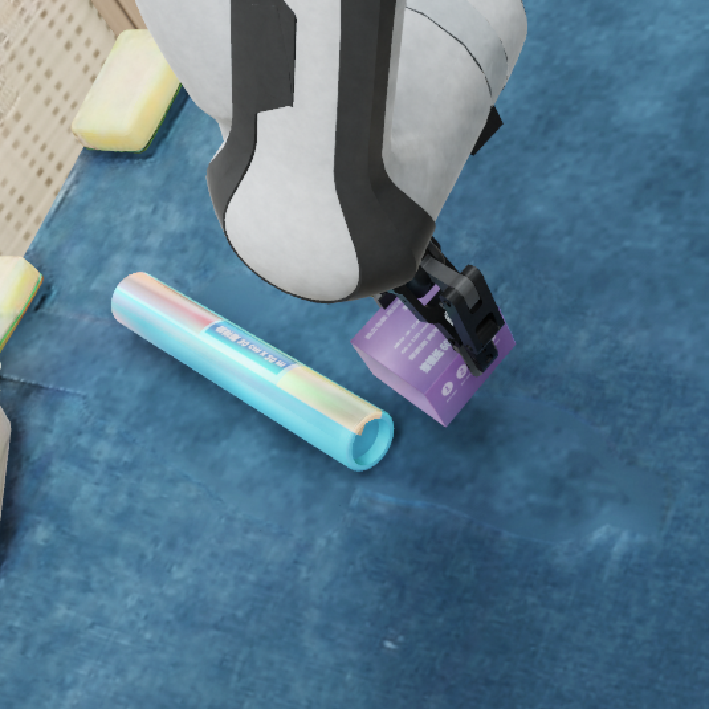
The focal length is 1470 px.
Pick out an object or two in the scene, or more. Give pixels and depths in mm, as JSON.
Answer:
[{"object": "yellow sponge", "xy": [142, 106], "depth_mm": 1273}, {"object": "blue cylindrical package", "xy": [325, 400], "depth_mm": 980}]

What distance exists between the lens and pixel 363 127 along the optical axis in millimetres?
553

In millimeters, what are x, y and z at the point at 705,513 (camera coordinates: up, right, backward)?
(-94, 207, -871)

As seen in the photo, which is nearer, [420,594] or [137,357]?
[420,594]

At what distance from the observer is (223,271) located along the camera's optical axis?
115.8 centimetres

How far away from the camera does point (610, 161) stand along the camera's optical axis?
1.058 metres

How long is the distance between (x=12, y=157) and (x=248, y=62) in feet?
3.858

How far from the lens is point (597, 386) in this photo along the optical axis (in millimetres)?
953

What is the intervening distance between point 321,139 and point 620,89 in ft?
1.903

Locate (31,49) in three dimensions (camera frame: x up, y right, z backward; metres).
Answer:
(0.343, -0.364, -1.657)

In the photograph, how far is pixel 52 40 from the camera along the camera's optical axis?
5.507 feet

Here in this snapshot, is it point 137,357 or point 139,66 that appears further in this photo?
point 139,66

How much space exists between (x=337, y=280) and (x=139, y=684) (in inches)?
17.58

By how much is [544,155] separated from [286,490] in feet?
1.027

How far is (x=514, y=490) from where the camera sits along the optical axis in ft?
3.064

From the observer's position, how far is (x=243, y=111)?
57.4 centimetres

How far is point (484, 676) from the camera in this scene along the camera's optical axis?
0.870 metres

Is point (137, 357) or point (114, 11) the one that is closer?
point (137, 357)
